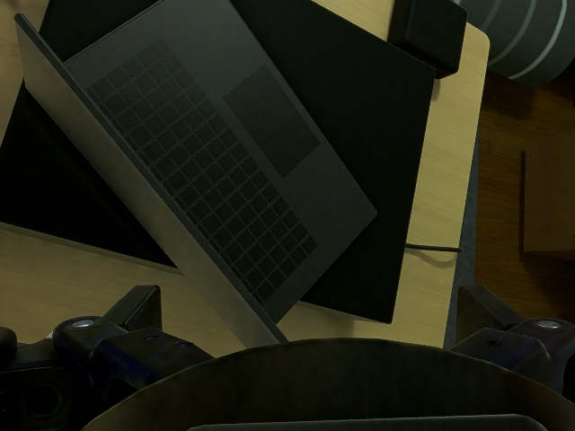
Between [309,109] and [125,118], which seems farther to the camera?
[309,109]

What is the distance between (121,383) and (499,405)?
0.08 metres

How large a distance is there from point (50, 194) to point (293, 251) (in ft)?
0.84

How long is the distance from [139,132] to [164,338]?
50.2 centimetres

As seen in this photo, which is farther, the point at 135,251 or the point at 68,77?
the point at 135,251

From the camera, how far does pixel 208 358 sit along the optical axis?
3.60 inches

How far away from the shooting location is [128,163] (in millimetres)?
356

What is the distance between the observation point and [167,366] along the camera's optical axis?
0.300ft

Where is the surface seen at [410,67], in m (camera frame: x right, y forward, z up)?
(0.163, 0.785, 0.197)

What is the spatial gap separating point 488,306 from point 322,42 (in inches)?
24.17

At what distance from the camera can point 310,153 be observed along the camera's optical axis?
0.68 metres

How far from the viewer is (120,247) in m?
0.57

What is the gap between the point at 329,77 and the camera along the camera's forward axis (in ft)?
2.35

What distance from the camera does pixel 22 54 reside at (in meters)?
0.39

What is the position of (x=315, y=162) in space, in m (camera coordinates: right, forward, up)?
(0.033, 0.679, 0.062)

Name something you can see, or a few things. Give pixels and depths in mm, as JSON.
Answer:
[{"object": "laptop", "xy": [126, 102], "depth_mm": 573}]

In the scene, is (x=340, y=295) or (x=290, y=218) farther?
(x=340, y=295)

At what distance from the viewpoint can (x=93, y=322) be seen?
126 millimetres
